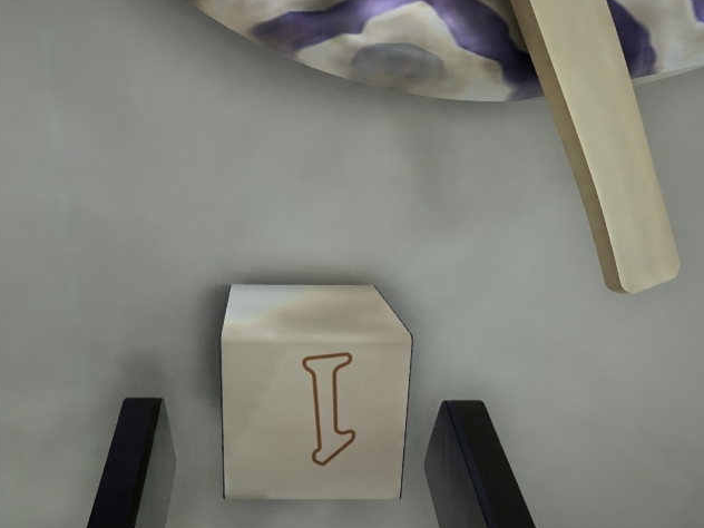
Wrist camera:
Is the letter cube seen at x=323, y=399's width under 67 millimeters? Reply YES or NO.

YES

Say the depth of the beige spoon seen at x=604, y=134. Reply in plain English.

Maybe 61 millimeters.

Depth reading at the letter cube seen at x=323, y=399? Reply in plain English.

Roughly 83 millimeters from the viewpoint.

